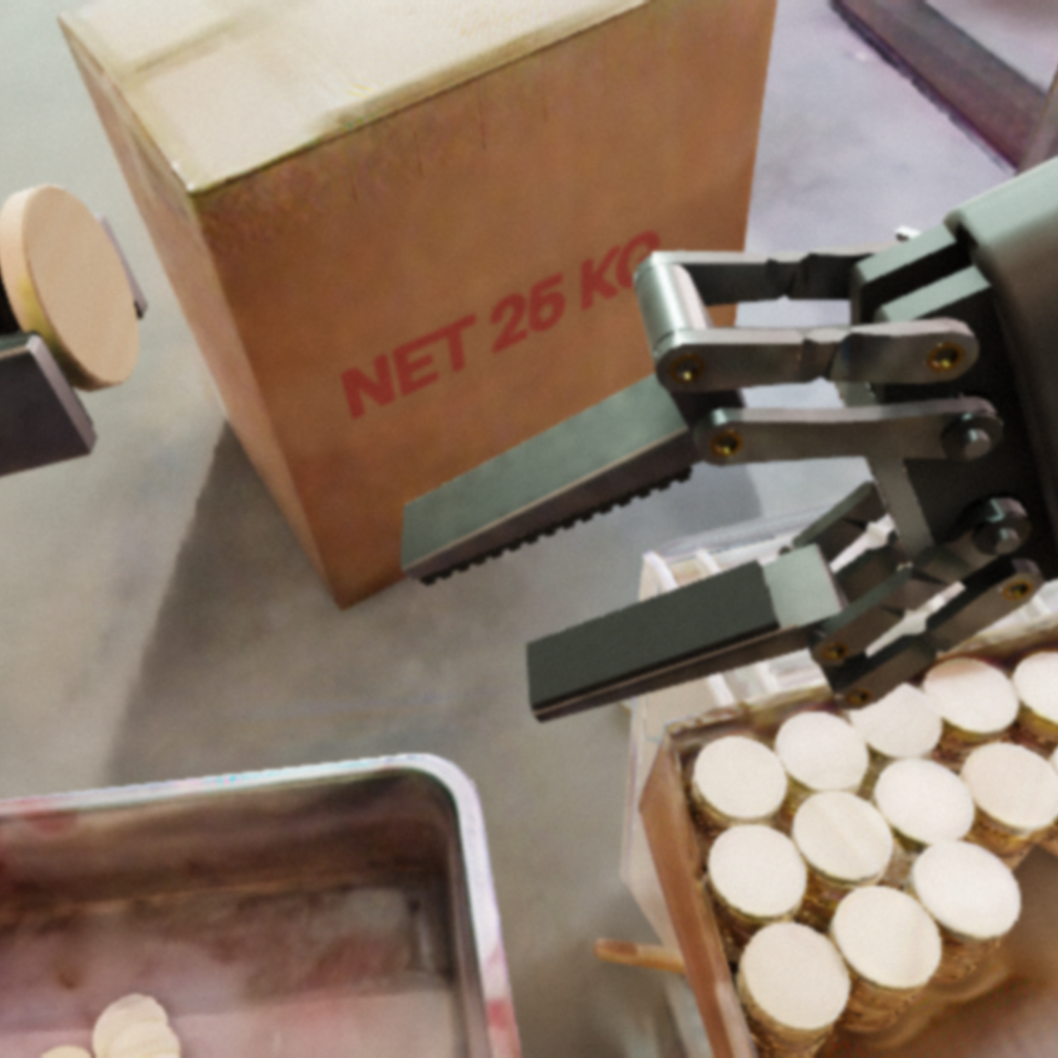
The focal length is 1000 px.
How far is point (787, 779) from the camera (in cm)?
39.8
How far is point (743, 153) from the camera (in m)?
1.09
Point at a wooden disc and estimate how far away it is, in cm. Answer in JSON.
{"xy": [49, 232], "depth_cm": 16.3}
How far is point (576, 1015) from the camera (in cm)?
96.6
